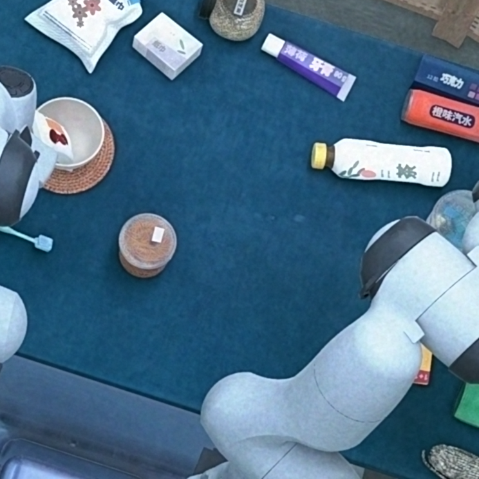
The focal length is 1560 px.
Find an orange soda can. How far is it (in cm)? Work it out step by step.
Location: (467, 118)
Edge pixels: (439, 130), (447, 99)
Size in pixels = √((447 − 439)² + (130 − 99)²) = 32 px
Physical size ≈ 5.4 cm
Depth = focal length × physical size / size in pixels = 1560 × 5.4 / 32 = 263.2 cm
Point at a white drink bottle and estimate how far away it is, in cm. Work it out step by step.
Location: (429, 159)
Edge pixels: (386, 179), (389, 144)
Size in pixels = √((389 − 386)² + (179 − 144)²) = 35 px
Physical size ≈ 5.7 cm
Depth = focal length × physical size / size in pixels = 1560 × 5.7 / 35 = 254.1 cm
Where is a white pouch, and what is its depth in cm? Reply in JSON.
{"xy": [93, 18], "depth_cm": 260.3}
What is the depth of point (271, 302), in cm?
246.6
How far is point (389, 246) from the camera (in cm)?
182.8
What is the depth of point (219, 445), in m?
2.006
